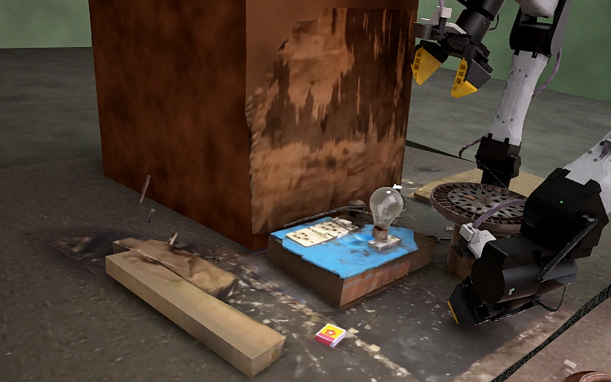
Which is further off, the blue-topped rectangular block at (305,251) or the yellow pink matchbox at (333,337)?
Answer: The blue-topped rectangular block.
delta depth the point at (410,267) vs the point at (209,305)? No need to be exact.
Answer: About 18 cm.
Quick sanity check: the point at (527,224) more than 50 cm out from the camera?
Answer: Yes.
Can you tell how far the wooden plank at (193,315) is from the camera? No need to be exact.
Answer: About 73 cm.
